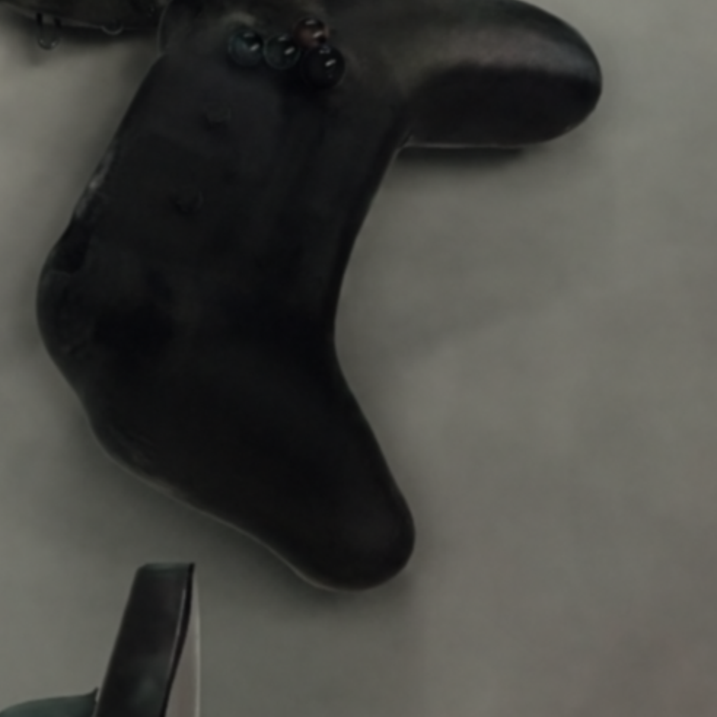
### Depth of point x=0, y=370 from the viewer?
33.4 centimetres.

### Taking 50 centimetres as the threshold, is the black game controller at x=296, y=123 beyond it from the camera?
Nope.

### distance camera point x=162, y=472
28.7 centimetres.

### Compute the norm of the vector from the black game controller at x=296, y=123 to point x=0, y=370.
10.2 centimetres.

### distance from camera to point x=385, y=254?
33.9 centimetres.

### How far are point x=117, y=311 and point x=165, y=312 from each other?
1.2 centimetres.

